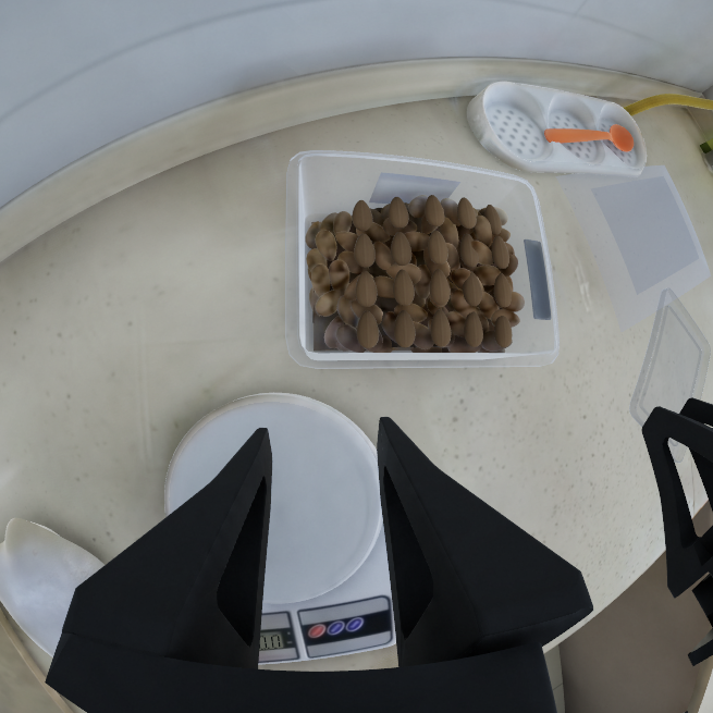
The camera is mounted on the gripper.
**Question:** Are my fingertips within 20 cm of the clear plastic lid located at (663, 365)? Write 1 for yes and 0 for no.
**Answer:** 0

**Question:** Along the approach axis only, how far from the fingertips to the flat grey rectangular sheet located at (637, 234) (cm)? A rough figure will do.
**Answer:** 24 cm.

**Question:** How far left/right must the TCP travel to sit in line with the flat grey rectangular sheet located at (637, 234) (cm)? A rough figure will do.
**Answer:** 34 cm right.

